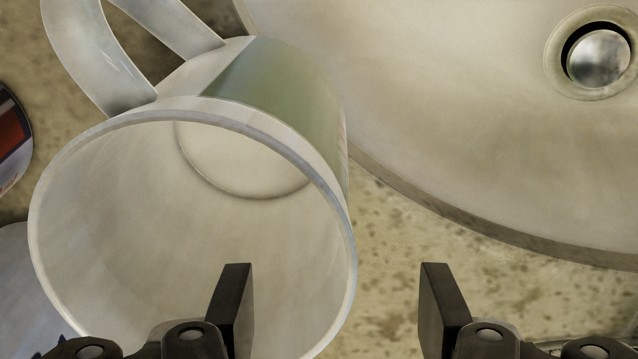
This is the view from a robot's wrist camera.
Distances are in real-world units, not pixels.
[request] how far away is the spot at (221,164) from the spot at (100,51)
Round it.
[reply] 12 centimetres
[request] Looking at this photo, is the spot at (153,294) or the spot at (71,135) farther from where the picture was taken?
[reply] the spot at (71,135)
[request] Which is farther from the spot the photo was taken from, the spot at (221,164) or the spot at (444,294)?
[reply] the spot at (221,164)
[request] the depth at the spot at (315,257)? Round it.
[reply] 23 centimetres
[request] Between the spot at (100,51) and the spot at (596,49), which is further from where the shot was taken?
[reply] the spot at (596,49)
